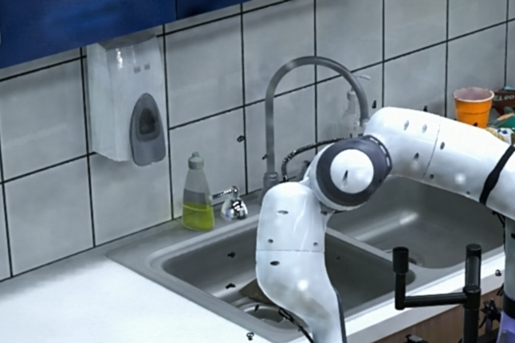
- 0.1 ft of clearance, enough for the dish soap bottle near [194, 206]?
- Nope.
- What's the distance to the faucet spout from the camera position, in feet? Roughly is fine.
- 12 ft.
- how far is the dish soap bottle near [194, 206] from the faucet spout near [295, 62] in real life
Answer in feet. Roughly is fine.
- 1 ft.
